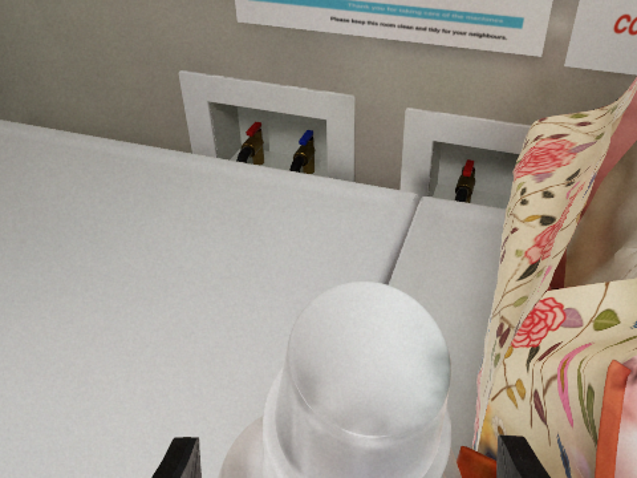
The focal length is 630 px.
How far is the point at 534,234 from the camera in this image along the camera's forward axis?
40.9cm

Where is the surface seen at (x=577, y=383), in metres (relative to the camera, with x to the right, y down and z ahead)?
(0.106, 0.059, 0.250)

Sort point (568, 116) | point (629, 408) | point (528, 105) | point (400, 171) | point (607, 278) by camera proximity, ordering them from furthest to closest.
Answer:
1. point (400, 171)
2. point (528, 105)
3. point (568, 116)
4. point (607, 278)
5. point (629, 408)

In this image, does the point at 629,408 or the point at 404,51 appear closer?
the point at 629,408

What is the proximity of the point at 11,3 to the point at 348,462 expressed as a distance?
1040mm

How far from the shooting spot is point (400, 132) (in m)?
0.881

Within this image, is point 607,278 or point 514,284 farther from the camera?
point 514,284

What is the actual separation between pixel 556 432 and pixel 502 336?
0.090 meters

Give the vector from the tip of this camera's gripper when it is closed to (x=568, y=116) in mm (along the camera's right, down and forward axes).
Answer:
(195, -165, 311)

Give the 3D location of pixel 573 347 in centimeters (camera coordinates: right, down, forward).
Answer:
(11.2, 4.7, 26.9)

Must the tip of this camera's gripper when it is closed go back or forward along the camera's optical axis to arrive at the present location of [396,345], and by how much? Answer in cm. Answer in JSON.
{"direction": "back", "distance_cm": 2.5}

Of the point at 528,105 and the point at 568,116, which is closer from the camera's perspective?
the point at 568,116

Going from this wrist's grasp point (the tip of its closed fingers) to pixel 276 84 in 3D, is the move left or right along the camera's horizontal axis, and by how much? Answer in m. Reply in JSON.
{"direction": "left", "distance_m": 0.070}

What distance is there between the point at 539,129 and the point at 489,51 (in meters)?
0.305

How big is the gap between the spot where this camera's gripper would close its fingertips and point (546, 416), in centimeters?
12.7

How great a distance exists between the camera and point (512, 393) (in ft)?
0.995

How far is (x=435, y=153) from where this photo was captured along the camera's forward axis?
0.919m

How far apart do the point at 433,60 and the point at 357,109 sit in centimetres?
13.2

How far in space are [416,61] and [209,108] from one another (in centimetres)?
33.4

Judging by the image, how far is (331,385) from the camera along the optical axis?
0.520 ft

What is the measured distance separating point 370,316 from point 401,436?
1.45 inches

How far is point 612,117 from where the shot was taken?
18.21 inches

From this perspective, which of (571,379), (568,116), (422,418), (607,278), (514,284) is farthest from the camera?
(568,116)

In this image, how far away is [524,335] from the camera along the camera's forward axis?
0.944 feet

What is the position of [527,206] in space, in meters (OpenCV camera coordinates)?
(0.148, -0.023, 0.435)

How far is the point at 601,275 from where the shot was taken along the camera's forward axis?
1.074 feet

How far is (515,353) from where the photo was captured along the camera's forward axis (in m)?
0.297
